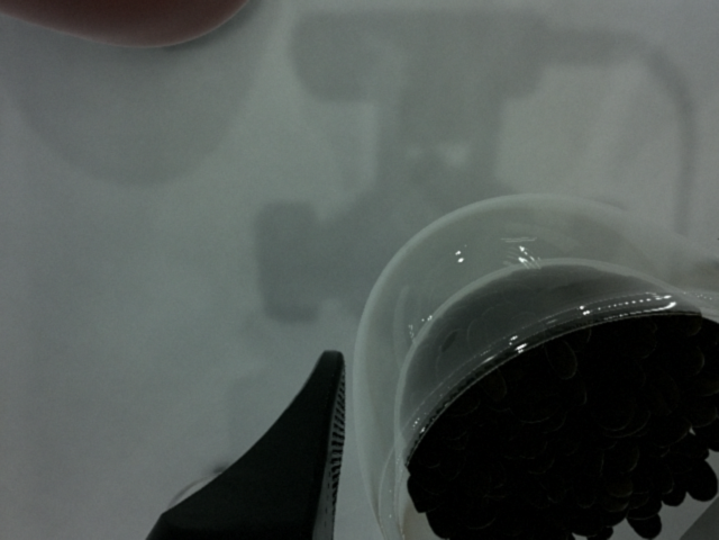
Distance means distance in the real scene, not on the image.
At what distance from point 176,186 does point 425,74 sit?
10.7cm

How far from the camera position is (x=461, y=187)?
17.5cm

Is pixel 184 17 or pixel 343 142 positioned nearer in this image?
pixel 184 17

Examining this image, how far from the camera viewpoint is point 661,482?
93 mm

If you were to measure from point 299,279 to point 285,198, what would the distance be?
0.123 ft

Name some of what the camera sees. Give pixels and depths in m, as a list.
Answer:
- bean [703, 413]: 0.086 m
- clear coffee cup [447, 296]: 0.080 m

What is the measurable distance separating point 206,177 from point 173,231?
0.094 ft

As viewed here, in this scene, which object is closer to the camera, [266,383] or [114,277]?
[114,277]

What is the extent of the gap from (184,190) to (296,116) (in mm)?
55

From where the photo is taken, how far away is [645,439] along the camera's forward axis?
0.093 metres

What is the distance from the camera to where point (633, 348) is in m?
0.083

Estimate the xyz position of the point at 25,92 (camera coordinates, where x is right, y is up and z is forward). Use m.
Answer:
(-0.123, 0.065, 0.155)

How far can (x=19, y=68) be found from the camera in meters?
0.152

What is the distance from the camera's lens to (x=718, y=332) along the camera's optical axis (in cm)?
8.3

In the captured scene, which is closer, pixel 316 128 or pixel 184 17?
pixel 184 17

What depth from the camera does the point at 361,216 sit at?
7.05 inches

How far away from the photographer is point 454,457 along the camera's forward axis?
0.297 ft

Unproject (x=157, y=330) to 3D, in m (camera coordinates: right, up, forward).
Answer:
(-0.096, -0.029, 0.200)
